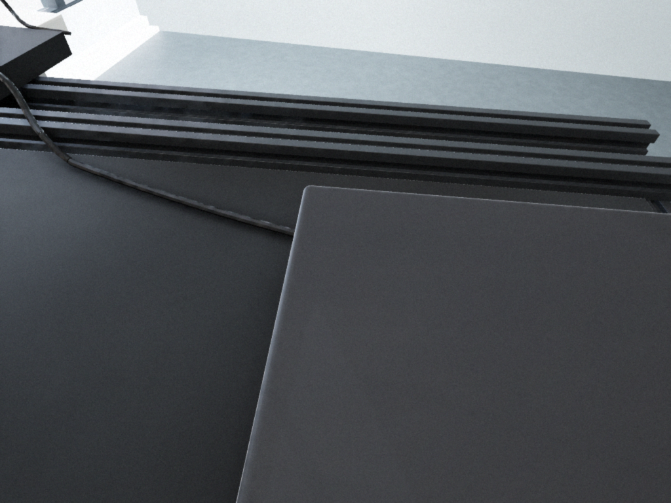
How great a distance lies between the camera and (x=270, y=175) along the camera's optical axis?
0.377m

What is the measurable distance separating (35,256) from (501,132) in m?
0.441

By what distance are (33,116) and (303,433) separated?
1.331 feet

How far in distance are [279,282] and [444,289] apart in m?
0.130

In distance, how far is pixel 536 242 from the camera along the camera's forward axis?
22.9cm

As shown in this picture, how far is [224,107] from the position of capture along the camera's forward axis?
42.5cm

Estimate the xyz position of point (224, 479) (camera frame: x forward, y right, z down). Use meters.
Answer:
(0.202, -0.056, 0.115)

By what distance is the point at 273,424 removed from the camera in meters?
0.154

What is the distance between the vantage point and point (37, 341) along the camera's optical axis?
25.1 centimetres

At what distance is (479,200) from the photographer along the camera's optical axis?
0.253 metres

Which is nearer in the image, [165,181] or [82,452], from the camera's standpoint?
[82,452]

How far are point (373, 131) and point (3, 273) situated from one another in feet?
1.136

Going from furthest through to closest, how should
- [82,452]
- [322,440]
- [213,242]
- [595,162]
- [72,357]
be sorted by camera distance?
[595,162] → [213,242] → [72,357] → [82,452] → [322,440]

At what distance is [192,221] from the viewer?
0.331 meters

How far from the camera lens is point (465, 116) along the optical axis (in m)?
0.419

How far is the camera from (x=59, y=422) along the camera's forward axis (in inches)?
8.59

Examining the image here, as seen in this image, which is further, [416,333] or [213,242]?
[213,242]

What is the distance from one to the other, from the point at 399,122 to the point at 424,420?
33.5cm

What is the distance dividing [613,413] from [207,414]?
0.644 feet

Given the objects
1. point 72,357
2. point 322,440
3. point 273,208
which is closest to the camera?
point 322,440

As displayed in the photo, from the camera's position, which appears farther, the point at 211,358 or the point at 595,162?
the point at 595,162

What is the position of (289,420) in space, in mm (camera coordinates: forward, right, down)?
(156, -18, 66)

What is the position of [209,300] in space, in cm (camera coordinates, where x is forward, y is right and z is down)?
(27.7, -8.7, 3.4)
